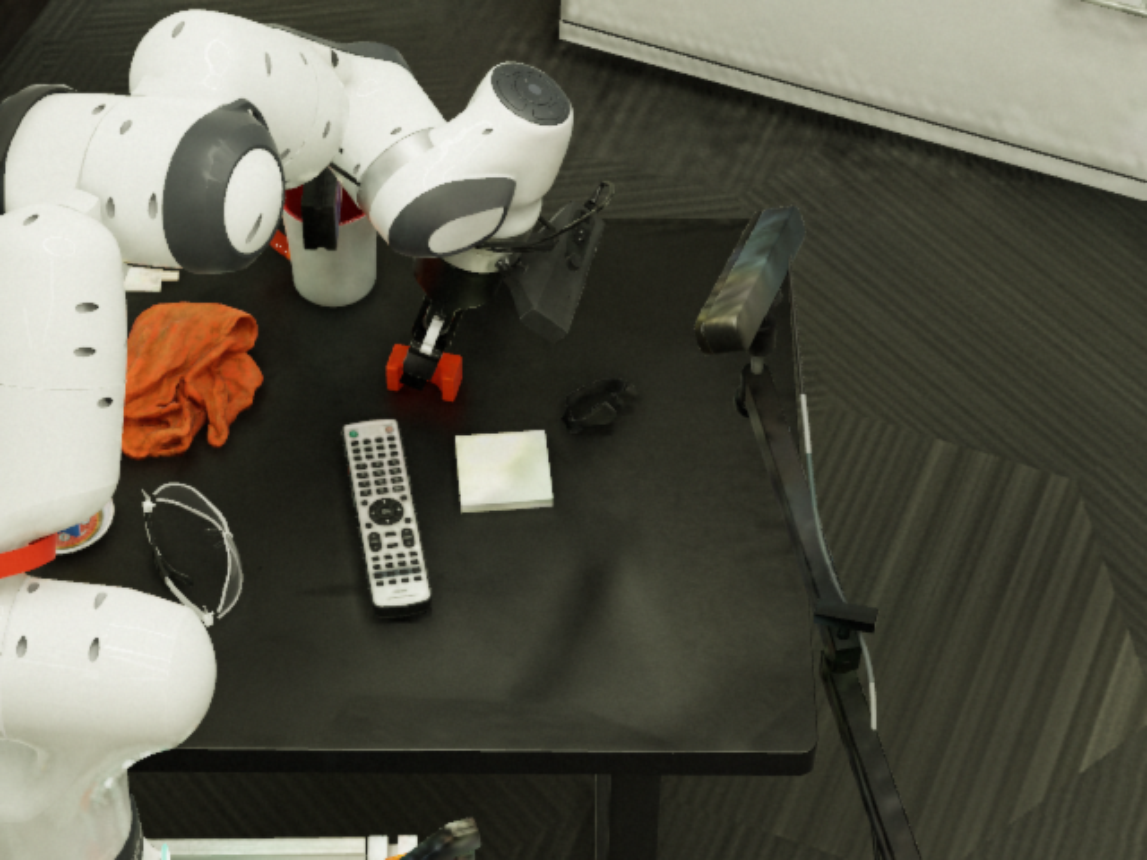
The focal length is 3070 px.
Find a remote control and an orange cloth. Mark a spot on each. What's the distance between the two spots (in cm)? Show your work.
Remote control: pixel (398, 529), depth ≈ 254.0 cm
Orange cloth: pixel (187, 373), depth ≈ 264.8 cm
Offset in the image plane ≈ 23.0 cm
Depth offset = 264.8 - 254.0 = 10.8 cm
Total distance = √(offset in the image plane² + depth offset²) = √(23.0² + 10.8²) = 25.4 cm
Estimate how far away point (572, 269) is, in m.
2.534
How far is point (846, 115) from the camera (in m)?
4.125
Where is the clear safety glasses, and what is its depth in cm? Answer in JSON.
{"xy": [189, 495], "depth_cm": 256.8}
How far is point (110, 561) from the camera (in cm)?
254.0
